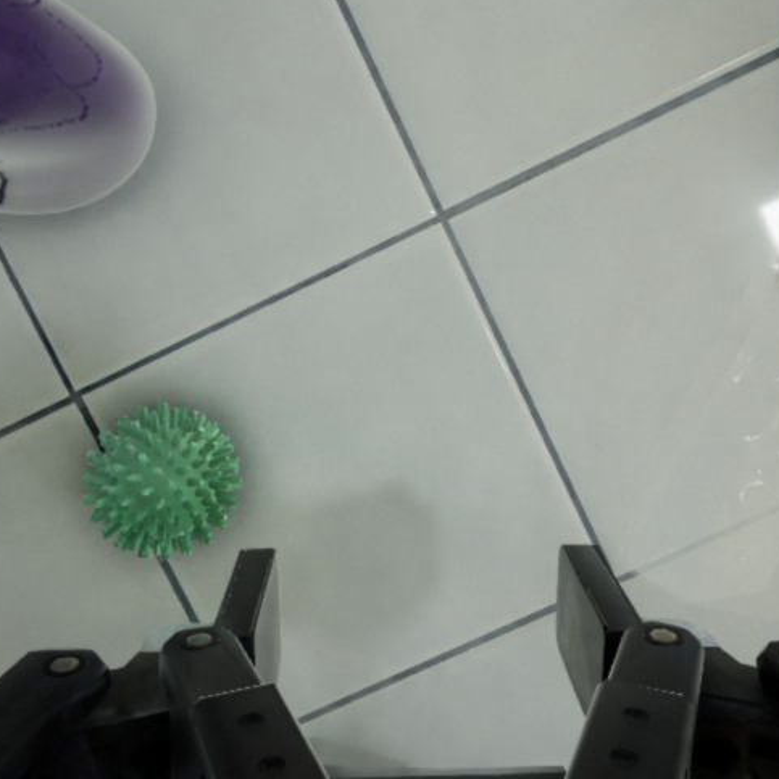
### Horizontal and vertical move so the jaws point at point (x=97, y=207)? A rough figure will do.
Approximately 3 inches to the left and 3 inches up.

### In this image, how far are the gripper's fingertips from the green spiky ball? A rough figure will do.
Distance is 3 inches.

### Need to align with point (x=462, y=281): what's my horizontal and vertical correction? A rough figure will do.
The move is 1 inch to the right and 2 inches up.

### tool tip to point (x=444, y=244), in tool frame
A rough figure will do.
To get to point (x=444, y=244): 0 inches to the right, 2 inches up and 3 inches forward.

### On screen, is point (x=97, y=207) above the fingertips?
Yes.

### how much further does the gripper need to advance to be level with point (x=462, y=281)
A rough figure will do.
That'd be 3 inches.

